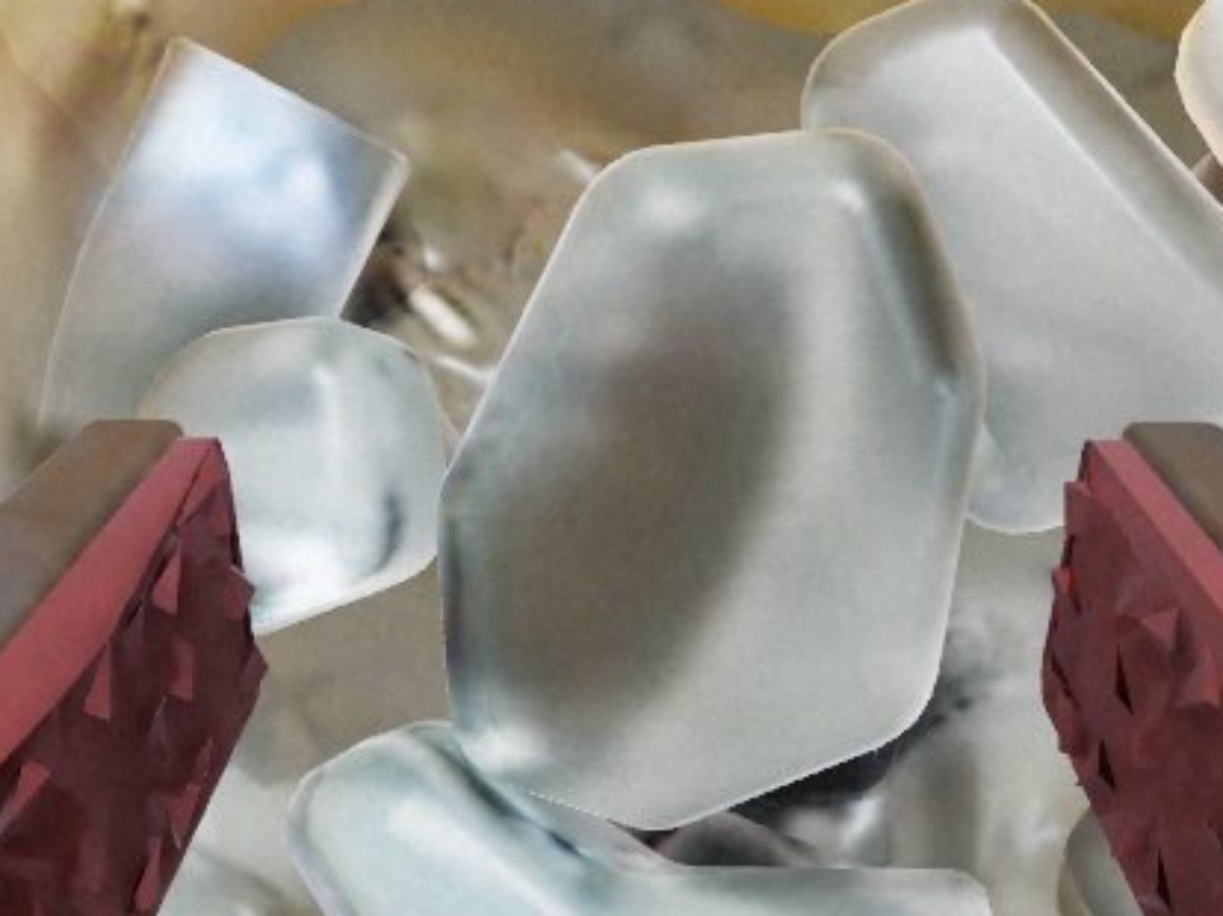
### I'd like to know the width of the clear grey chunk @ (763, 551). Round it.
3 centimeters.

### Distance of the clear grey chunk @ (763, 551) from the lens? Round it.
8 centimeters.

